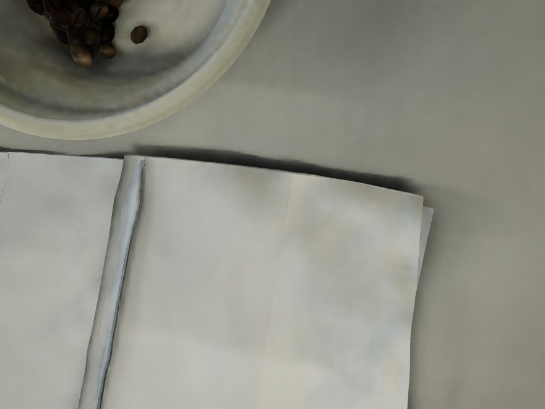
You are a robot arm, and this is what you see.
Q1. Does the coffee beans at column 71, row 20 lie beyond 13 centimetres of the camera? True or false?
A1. true

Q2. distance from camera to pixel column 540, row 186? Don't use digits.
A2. twenty-two centimetres

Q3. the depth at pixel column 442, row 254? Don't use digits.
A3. twenty-three centimetres

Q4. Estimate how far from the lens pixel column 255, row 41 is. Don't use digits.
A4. twenty-three centimetres

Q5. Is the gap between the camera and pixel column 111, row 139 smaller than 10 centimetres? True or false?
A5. false

